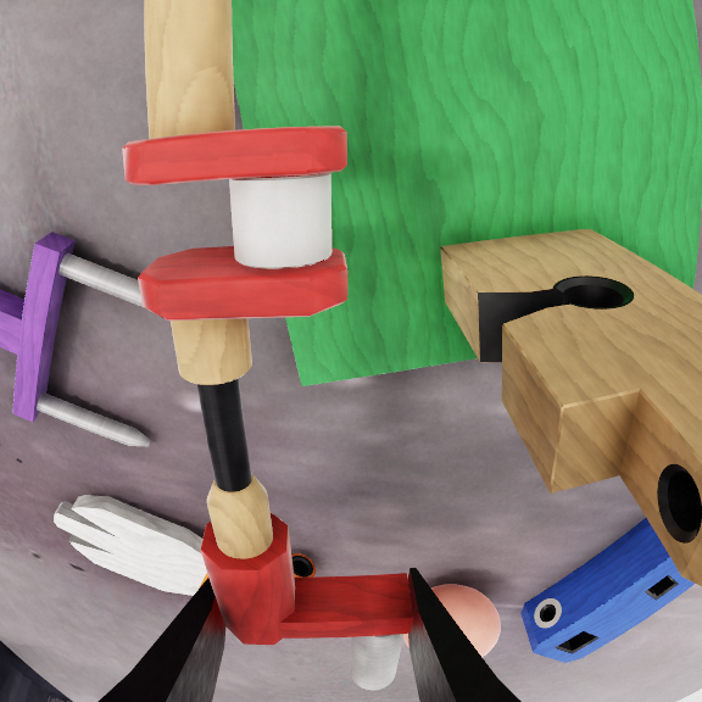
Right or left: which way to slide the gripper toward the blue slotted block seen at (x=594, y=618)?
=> right
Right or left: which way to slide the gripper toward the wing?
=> left
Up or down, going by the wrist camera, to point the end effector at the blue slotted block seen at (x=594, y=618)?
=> down
